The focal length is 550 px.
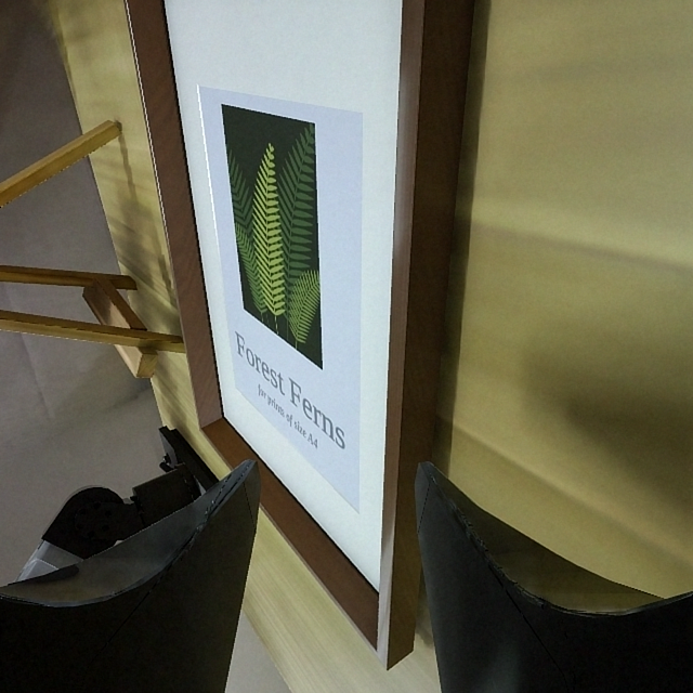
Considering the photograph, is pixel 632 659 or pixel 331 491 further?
pixel 331 491

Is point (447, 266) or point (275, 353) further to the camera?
point (275, 353)

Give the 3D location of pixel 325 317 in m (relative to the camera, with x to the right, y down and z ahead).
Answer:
(-0.010, -0.013, 0.254)

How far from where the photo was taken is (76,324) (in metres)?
0.461

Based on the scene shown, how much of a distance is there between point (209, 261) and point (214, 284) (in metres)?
0.015

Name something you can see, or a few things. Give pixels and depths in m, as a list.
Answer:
- light wooden easel (121, 334): 0.475 m

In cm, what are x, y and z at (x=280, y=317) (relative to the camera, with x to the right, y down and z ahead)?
(-3.5, -1.5, 29.2)

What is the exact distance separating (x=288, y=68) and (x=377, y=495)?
19.1 cm

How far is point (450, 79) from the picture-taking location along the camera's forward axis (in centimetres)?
14.8

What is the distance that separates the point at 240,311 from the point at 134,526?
1.085 feet

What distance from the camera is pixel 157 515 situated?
0.572 m

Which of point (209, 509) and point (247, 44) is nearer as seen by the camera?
point (209, 509)

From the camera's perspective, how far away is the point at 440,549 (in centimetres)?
11.5

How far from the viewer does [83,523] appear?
0.532m

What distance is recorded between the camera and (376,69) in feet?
0.580

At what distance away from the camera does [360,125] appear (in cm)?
19.2

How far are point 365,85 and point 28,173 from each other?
14.52 inches

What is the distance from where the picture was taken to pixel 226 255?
32.9 cm
